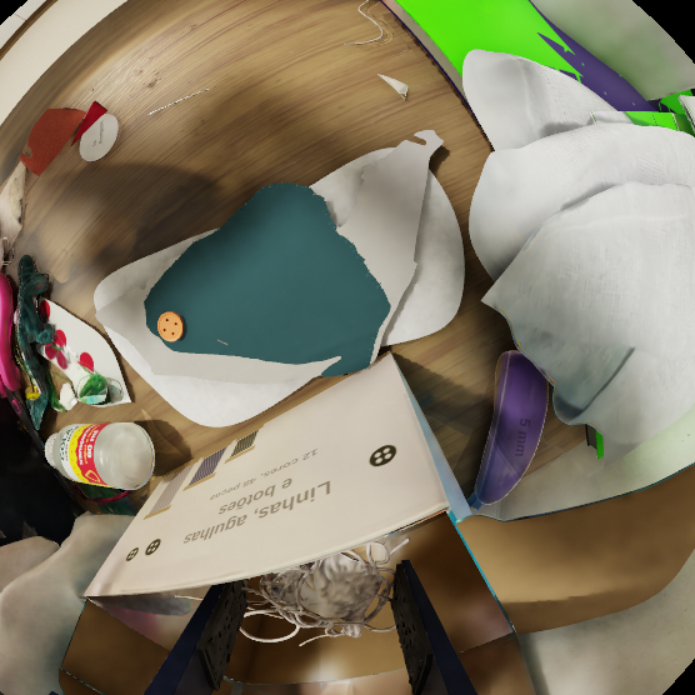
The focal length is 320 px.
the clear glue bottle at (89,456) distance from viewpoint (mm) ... 122
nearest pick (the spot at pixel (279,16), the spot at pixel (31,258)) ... spot at pixel (279,16)
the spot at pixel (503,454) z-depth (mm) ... 152
